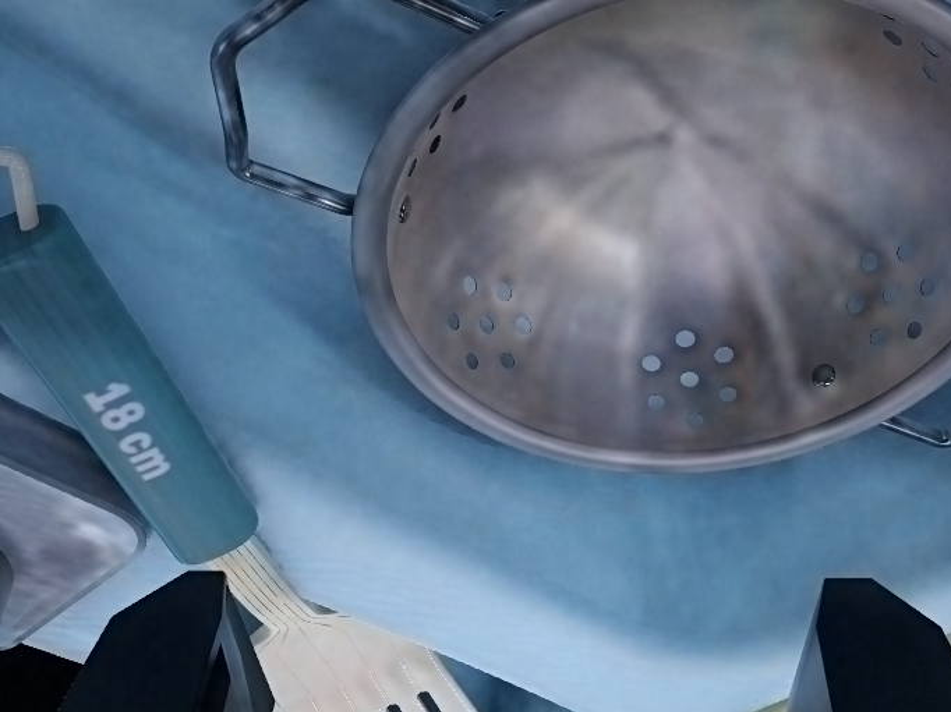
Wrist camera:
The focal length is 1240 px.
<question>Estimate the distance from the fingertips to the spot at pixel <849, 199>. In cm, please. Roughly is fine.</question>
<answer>About 11 cm</answer>
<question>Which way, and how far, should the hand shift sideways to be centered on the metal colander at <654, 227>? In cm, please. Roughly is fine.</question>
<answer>Right by 2 cm</answer>
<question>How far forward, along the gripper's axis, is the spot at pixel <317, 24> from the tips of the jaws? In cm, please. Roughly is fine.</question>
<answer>About 11 cm</answer>
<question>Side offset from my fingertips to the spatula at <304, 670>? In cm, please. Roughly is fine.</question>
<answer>Left by 4 cm</answer>
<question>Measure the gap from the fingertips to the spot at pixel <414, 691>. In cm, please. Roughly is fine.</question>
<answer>About 13 cm</answer>
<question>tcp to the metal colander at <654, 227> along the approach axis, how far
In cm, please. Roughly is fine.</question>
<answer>About 10 cm</answer>
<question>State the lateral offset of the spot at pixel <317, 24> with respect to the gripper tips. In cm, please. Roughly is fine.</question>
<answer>Left by 3 cm</answer>
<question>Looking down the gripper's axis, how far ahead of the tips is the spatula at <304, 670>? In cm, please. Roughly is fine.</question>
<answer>About 6 cm</answer>
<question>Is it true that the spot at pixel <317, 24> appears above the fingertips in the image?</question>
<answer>Yes</answer>
